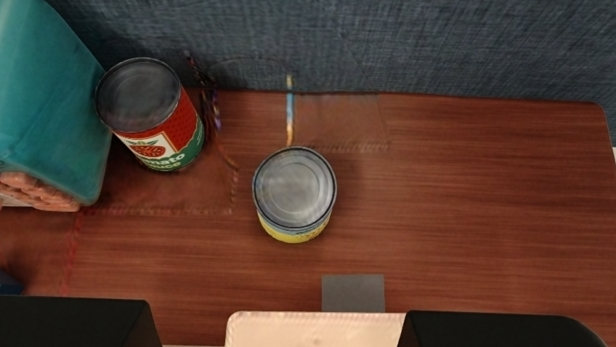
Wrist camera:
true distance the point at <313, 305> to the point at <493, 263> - 15.2 cm.
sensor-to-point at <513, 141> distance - 39.8 cm.
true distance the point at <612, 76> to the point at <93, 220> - 46.3 cm.
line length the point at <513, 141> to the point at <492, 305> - 14.7 cm.
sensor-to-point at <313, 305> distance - 34.9 cm.
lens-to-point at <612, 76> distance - 37.9 cm.
